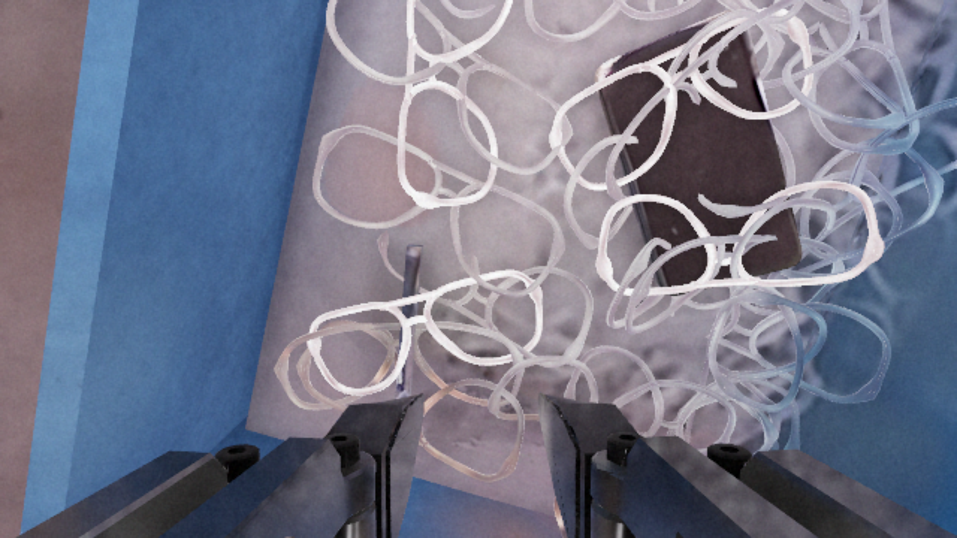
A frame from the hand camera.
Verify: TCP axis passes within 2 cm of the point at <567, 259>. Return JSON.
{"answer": false}
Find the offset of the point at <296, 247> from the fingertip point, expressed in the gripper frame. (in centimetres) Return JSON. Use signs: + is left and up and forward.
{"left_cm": 11.8, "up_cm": 3.5, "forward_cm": 22.6}
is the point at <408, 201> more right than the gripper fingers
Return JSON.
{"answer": false}
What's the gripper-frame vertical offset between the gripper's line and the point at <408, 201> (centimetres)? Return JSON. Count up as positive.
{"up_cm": 6.2}
